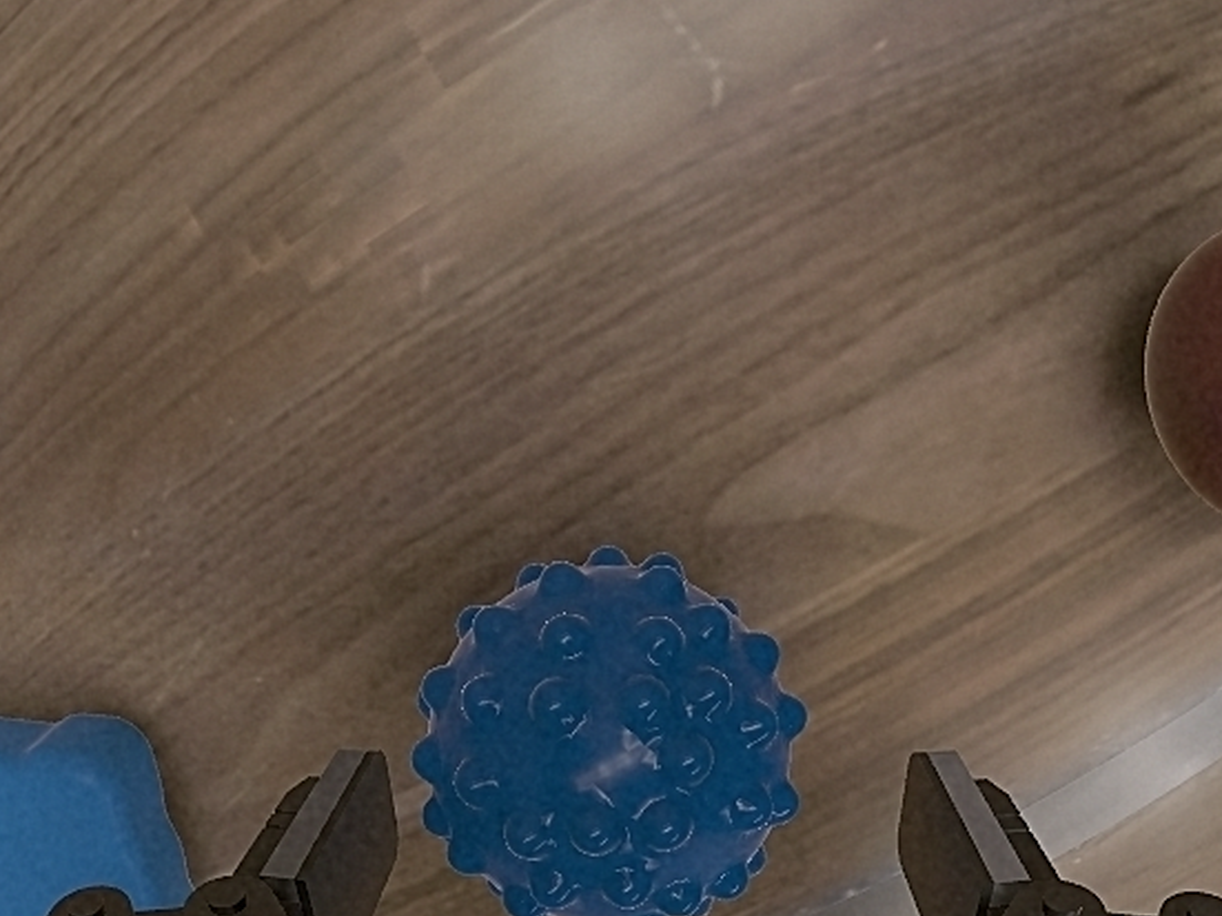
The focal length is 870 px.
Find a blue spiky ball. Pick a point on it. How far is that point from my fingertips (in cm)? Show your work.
Where the fingertips would meet: pixel (646, 786), depth ≈ 14.3 cm
Blue spiky ball: pixel (540, 715), depth ≈ 10.9 cm
Forward = object depth - fingertip depth = 10.9 - 14.3 = -3.4 cm
Right of the fingertips ≈ -1.3 cm
Down from the fingertips ≈ -1.9 cm
Total distance = sqrt(forward^2 + right^2 + down^2) = sqrt((-3.4)^2 + (-1.3)^2 + (-1.9)^2) = 4.1 cm
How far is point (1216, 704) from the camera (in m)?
0.171
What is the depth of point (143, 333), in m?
0.143
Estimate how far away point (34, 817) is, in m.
0.149
